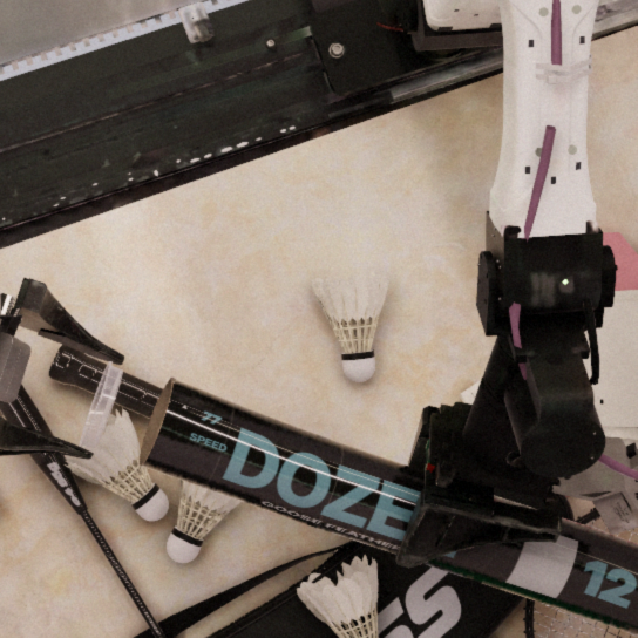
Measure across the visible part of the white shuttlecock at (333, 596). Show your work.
Actual size ≈ 6.0 cm
Endpoints: (299, 596), (377, 596)
Size in the image = 377 − 299 = 78 px
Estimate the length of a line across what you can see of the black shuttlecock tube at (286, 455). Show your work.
Actual size ≈ 6.4 cm
Endpoints: (266, 510), (297, 426)
Size in the image = √((297 − 266)² + (510 − 426)²) = 90 px
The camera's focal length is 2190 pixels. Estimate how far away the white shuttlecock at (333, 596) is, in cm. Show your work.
Distance = focal length × actual size / size in the image = 2190 × 6.0 / 78 = 168.5 cm
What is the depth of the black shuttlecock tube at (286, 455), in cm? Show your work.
Distance = focal length × actual size / size in the image = 2190 × 6.4 / 90 = 155.7 cm
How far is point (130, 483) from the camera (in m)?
1.750
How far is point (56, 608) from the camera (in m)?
1.736
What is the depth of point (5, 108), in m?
1.800
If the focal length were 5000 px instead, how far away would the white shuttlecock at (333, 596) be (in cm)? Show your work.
Distance = focal length × actual size / size in the image = 5000 × 6.0 / 78 = 384.6 cm
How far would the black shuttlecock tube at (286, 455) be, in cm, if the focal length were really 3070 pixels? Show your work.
Distance = focal length × actual size / size in the image = 3070 × 6.4 / 90 = 218.3 cm
